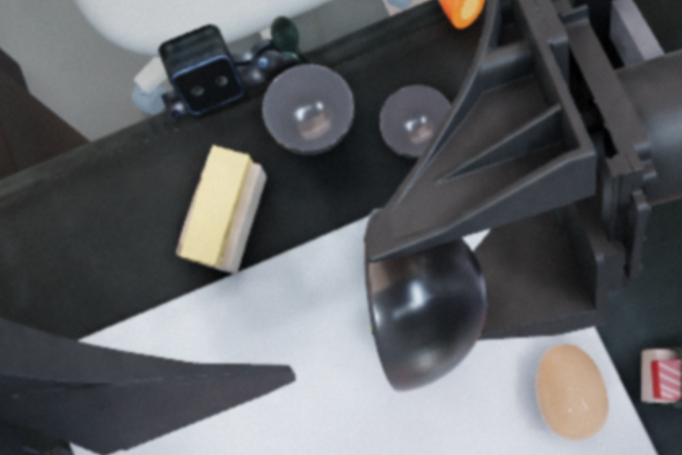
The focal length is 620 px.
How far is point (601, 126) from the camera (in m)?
0.231
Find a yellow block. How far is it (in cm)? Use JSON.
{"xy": [212, 234], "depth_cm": 41.0}
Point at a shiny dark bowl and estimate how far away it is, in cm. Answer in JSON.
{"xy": [420, 341], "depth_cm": 21.8}
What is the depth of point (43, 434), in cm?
42.9
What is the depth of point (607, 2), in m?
0.282
